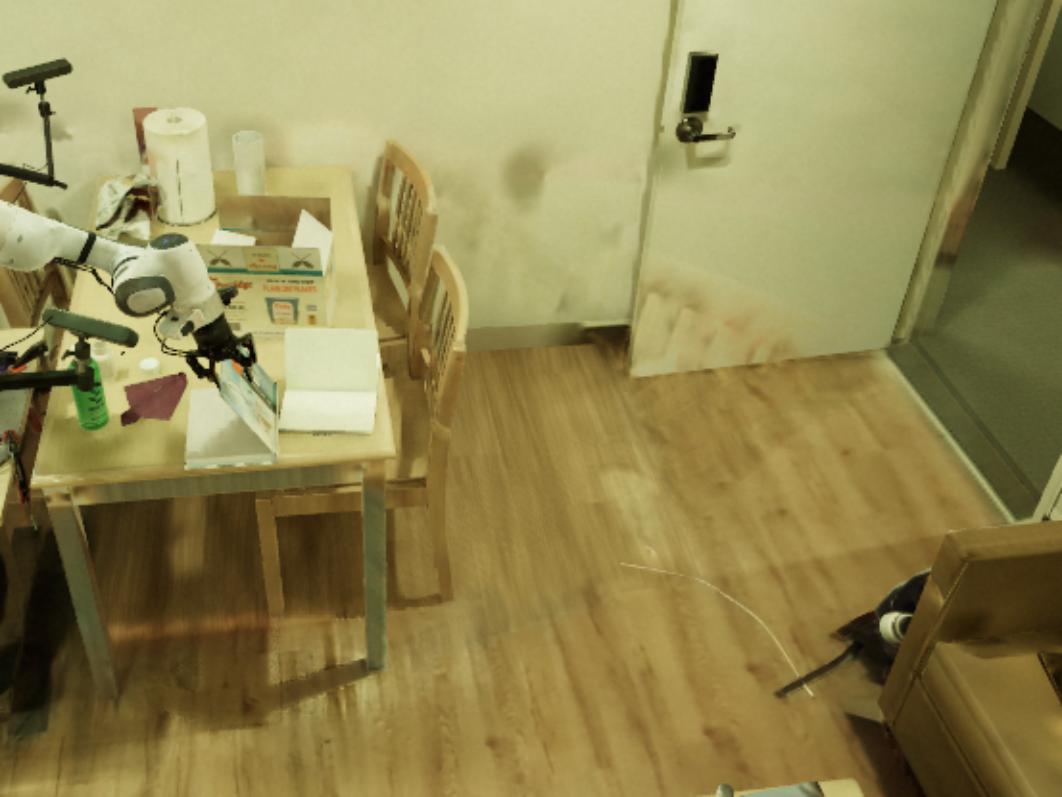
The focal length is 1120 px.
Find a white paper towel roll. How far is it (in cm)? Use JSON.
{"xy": [196, 179], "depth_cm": 309.9}
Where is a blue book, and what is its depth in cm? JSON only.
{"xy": [227, 436], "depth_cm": 239.9}
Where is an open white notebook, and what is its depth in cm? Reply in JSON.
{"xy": [346, 383], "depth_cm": 255.7}
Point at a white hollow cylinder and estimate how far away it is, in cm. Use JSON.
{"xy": [252, 164], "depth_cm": 308.6}
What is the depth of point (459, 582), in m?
3.118
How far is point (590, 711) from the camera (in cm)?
278.8
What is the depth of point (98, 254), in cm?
215.6
